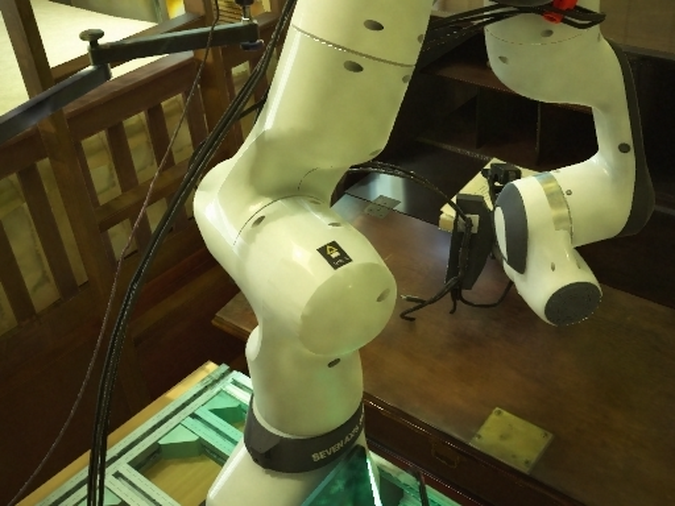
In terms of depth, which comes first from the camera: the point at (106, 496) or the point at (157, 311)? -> point at (106, 496)
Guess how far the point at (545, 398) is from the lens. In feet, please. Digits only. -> 3.4
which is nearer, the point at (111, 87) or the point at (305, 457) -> point at (305, 457)
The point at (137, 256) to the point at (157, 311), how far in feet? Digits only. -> 0.4
